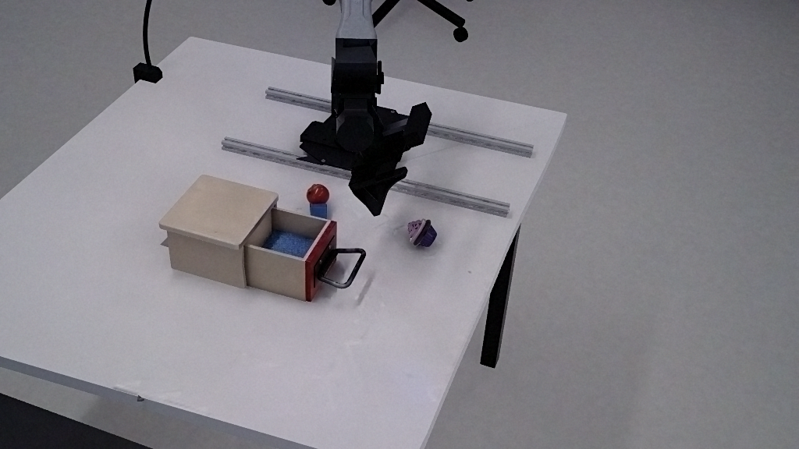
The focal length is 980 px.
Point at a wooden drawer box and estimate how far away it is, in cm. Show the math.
Position in the image: (211, 224)
Edges: (199, 276), (227, 180)
Span in pixels = sqrt((227 - 199)^2 + (276 - 180)^2) = 100 px
Real span ≈ 17.3 cm
Distance = focal length * real span / span in pixels = 980 * 17.3 / 100 = 169.5 cm
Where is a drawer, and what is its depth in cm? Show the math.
Position in the image: (261, 274)
Edges: (291, 297), (314, 215)
Span in pixels = sqrt((314 - 291)^2 + (297 - 215)^2) = 85 px
Real span ≈ 14.3 cm
Distance = focal length * real span / span in pixels = 980 * 14.3 / 85 = 164.9 cm
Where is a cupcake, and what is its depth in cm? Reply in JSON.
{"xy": [424, 230], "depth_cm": 170.7}
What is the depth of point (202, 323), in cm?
156.5
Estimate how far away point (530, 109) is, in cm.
211.7
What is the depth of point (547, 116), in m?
2.098
